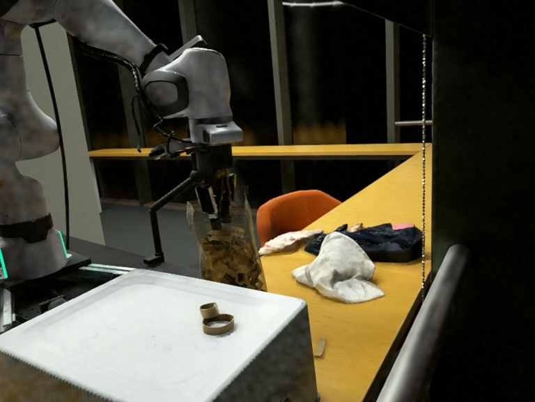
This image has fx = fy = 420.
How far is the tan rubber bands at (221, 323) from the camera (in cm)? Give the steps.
Real span ≈ 4.1 cm
Edge pixels: (202, 328), (234, 320)
Span in the image = sqrt((234 - 202)^2 + (328 - 320)^2) = 33 px
Depth = focal length * real span / span in the image = 420 * 4.1 / 33 = 52.2 cm
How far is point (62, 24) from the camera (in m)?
0.829
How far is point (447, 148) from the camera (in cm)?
68.4
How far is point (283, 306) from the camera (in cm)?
58.6
